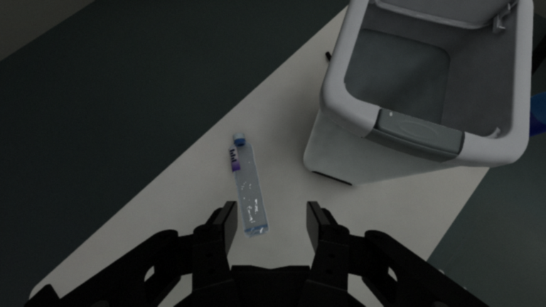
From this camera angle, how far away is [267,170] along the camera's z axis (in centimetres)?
51.4

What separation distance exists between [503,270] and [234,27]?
2317 mm

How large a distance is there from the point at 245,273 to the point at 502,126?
0.263 meters

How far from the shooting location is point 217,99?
1.441 metres

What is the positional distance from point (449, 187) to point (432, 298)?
568mm

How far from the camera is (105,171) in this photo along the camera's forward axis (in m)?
1.308

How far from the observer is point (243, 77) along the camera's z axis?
1.490 metres

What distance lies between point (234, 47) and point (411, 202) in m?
1.562

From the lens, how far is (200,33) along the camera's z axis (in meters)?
1.617

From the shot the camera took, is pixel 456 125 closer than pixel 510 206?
Yes

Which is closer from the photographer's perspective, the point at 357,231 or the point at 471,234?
the point at 357,231

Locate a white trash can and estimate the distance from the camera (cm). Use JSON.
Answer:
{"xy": [473, 75], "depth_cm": 25.2}

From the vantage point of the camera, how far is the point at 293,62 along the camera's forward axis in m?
0.606

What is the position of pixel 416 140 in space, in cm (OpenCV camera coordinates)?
(12.9, -1.2, 18.3)

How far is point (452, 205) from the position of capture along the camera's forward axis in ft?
1.572

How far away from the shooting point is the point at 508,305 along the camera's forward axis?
105.0cm

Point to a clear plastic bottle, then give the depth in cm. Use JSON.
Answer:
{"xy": [241, 162], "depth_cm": 46.9}

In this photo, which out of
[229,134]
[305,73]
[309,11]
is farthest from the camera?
[309,11]

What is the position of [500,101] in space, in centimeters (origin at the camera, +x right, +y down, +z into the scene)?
(22.6, -5.1, 20.2)
